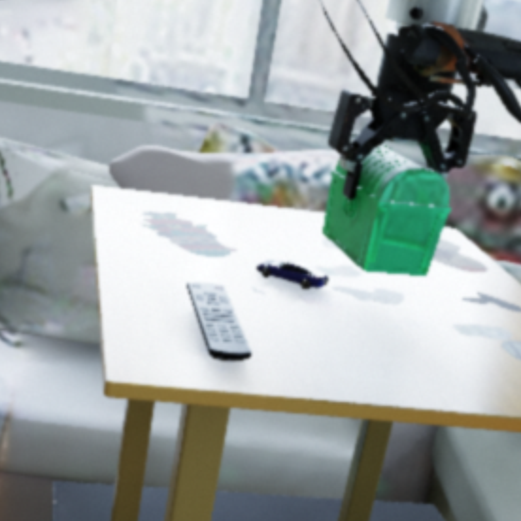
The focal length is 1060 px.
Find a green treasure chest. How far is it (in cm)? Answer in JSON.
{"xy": [391, 199], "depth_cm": 102.4}
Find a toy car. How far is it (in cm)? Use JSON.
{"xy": [306, 280], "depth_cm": 109.6}
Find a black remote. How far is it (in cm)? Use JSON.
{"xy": [221, 319], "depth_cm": 93.2}
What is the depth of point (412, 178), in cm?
102.0
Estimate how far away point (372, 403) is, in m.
0.858
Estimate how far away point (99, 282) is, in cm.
102.8
